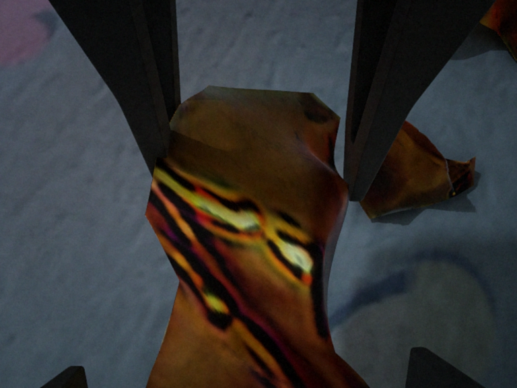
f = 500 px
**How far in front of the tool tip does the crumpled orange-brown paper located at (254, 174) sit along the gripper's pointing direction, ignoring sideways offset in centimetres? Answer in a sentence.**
Along where the gripper points, the separation between its tips and the crumpled orange-brown paper located at (254, 174) is 2.8 cm.

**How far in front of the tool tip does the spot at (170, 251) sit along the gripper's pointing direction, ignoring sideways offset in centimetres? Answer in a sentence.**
Along where the gripper points, the separation between its tips and the spot at (170, 251) is 1.0 cm.

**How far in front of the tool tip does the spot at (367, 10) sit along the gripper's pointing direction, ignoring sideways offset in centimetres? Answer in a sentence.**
Along where the gripper points, the separation between its tips and the spot at (367, 10) is 5.7 cm.

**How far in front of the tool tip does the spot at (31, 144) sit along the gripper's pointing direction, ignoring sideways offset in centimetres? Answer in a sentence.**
Along where the gripper points, the separation between its tips and the spot at (31, 144) is 13.6 cm.

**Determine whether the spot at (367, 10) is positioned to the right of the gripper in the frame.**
Yes

